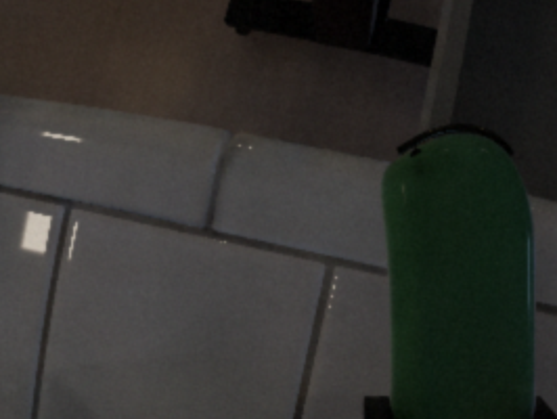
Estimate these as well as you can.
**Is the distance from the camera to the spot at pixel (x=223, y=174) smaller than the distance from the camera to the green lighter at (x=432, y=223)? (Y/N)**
N

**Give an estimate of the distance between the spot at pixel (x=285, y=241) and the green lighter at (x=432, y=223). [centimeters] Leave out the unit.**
10.2

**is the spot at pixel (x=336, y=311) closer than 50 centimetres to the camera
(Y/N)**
Y

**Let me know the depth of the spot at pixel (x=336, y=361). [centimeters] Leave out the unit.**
23.0

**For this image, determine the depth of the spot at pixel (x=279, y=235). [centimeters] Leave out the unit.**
23.6

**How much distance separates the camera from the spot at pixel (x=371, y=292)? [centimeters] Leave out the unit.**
23.1

